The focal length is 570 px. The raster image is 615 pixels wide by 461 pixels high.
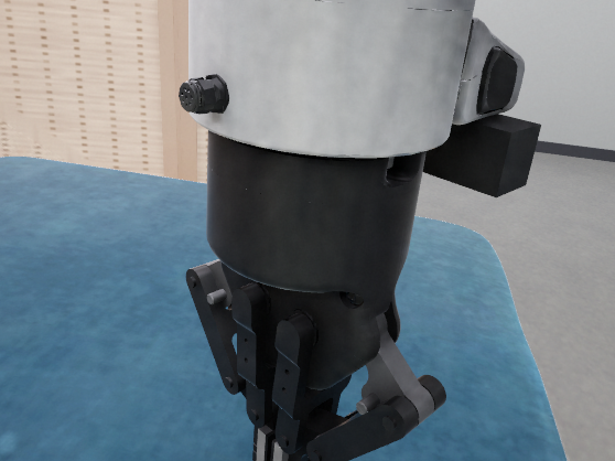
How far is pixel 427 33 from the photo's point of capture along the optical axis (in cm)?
14.8

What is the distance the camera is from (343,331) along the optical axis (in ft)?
0.640

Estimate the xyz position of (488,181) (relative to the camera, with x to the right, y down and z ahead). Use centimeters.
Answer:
(6.8, -1.8, 21.2)

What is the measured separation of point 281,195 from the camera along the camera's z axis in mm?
167

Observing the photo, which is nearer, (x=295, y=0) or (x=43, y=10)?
(x=295, y=0)

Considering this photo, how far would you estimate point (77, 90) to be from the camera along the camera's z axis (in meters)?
1.094

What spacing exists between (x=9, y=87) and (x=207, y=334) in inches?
40.59

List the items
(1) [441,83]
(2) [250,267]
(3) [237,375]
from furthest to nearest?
1. (3) [237,375]
2. (2) [250,267]
3. (1) [441,83]

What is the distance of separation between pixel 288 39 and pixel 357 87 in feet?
0.071

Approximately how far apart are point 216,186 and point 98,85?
101.8 centimetres

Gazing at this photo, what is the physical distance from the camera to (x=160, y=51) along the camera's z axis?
1064 millimetres

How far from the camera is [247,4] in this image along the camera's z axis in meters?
0.143

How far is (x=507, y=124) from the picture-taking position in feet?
0.701

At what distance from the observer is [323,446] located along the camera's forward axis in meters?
0.217

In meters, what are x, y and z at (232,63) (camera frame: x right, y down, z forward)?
(-0.020, -0.045, 0.152)

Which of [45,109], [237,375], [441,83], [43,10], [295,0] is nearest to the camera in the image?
[295,0]

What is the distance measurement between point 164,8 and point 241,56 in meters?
0.984

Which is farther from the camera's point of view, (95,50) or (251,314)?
(95,50)

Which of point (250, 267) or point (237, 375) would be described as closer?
point (250, 267)

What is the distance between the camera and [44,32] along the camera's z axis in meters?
1.044

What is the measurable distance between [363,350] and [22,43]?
3.580ft

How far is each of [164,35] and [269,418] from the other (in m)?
0.955

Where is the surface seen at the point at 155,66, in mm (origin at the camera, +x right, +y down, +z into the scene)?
(-291, -314, 1083)
